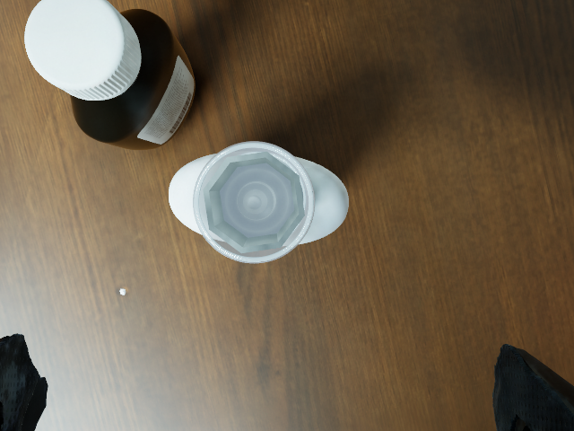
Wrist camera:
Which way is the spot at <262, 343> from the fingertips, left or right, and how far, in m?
left: 0.009 m

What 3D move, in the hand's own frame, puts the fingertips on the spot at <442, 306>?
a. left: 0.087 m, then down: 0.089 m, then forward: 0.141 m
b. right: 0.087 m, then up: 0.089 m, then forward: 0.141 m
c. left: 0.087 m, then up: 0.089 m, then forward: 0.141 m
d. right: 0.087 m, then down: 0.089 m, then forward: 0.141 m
d.

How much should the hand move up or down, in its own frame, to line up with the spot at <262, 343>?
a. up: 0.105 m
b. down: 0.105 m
b.

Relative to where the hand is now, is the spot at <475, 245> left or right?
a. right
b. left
a.

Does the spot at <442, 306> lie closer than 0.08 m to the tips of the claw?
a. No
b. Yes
a.

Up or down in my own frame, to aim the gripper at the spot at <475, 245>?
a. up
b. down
b.

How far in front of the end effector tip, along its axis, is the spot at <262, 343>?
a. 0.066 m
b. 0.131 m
b.

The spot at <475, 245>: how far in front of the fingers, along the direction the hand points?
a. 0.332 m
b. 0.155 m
b.

